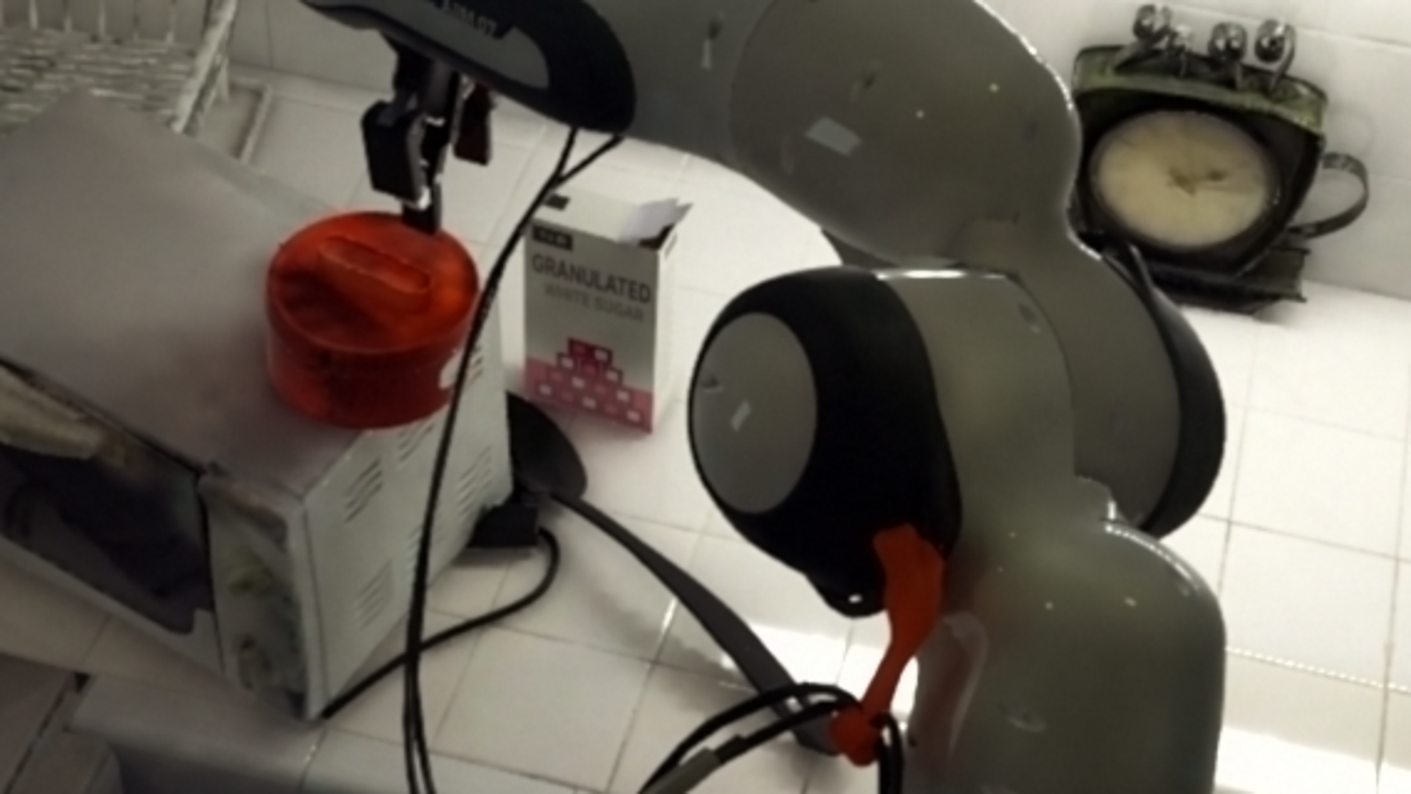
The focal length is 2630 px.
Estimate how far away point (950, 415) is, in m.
0.889
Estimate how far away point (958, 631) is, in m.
0.890
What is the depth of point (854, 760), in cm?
87.8
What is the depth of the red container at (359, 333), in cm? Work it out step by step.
Real span: about 13.3 cm
Opposite edges: (332, 426), (394, 213)
Apparent span = sqrt((394 - 332)^2 + (426 - 213)^2) = 222 px
Distance = focal length * real span / apparent span = 2630 * 13.3 / 222 = 157.6 cm
